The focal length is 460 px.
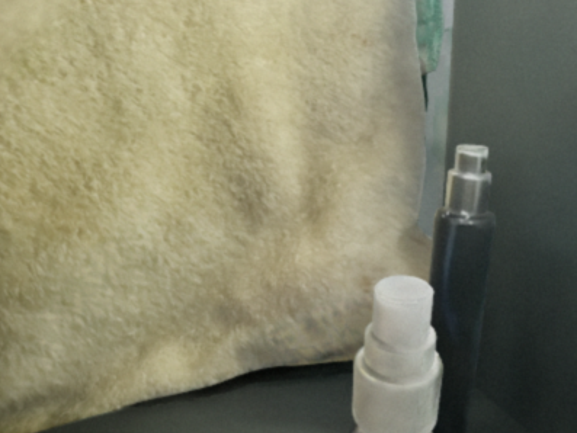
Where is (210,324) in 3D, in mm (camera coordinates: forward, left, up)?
(294, 47, -68)

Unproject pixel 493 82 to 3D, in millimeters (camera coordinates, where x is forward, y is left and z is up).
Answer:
(230, -109, 71)

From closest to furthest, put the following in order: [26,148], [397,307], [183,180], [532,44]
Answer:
[397,307]
[532,44]
[26,148]
[183,180]

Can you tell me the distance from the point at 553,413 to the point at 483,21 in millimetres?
207

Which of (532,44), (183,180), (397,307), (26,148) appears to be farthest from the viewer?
(183,180)

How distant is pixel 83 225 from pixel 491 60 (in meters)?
0.24

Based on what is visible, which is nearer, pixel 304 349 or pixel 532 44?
pixel 532 44

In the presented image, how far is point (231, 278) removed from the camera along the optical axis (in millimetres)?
291

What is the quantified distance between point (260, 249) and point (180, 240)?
0.158 feet

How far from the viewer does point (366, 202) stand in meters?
0.28

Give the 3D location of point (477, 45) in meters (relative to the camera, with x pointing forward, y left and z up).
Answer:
(0.239, -0.103, 0.093)

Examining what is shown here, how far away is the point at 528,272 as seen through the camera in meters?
0.22

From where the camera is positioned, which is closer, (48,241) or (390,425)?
(390,425)

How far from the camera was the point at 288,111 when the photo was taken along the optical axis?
0.29 meters

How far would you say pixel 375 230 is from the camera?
0.911ft

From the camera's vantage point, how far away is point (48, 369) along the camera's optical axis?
293 mm

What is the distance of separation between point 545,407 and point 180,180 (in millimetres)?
237

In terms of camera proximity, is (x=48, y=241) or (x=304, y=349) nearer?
(x=48, y=241)

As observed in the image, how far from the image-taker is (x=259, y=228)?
0.958ft

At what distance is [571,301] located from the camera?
0.651 feet

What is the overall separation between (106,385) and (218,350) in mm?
70

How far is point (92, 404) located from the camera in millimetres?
287

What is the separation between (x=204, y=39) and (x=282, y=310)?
0.16 metres
